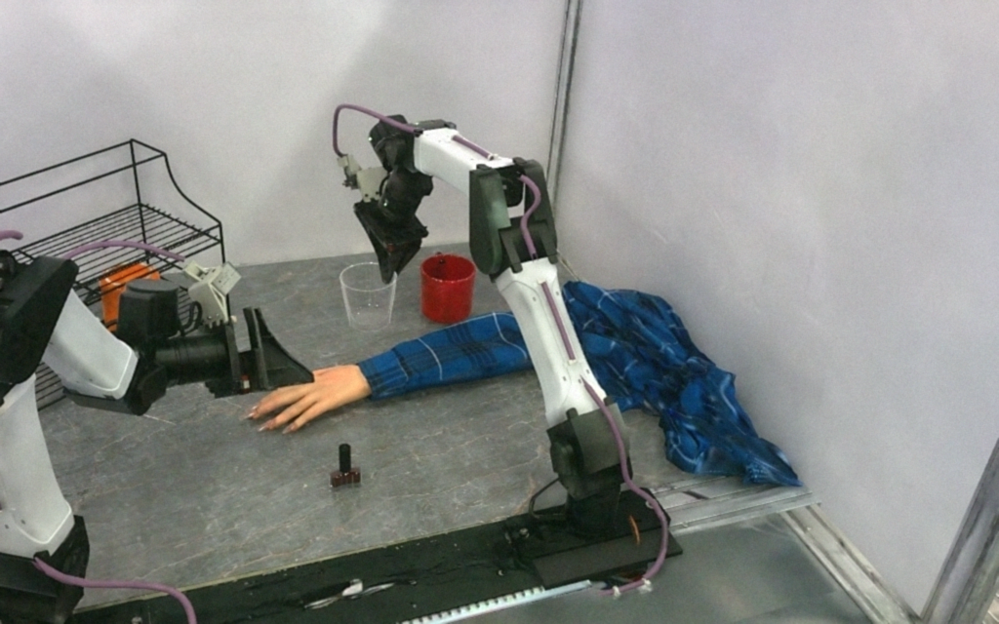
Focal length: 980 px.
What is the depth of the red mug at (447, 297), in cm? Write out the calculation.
True size ≈ 11.6 cm
Edges: (447, 254), (447, 323)
Apparent size = 323 - 254 = 69 px
Depth = focal length × true size / apparent size = 980 × 11.6 / 69 = 164.8 cm
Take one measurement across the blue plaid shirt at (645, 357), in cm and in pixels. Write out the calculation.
True size ≈ 41.3 cm
Edges: (572, 280), (764, 484)
Apparent size = √((764 - 572)² + (484 - 280)²) = 280 px
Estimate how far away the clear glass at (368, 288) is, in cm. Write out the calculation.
True size ≈ 10.9 cm
Edges: (368, 262), (368, 331)
Apparent size = 331 - 262 = 69 px
Depth = focal length × true size / apparent size = 980 × 10.9 / 69 = 154.8 cm
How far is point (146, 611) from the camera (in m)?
1.034
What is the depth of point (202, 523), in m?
1.170
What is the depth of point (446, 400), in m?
1.408
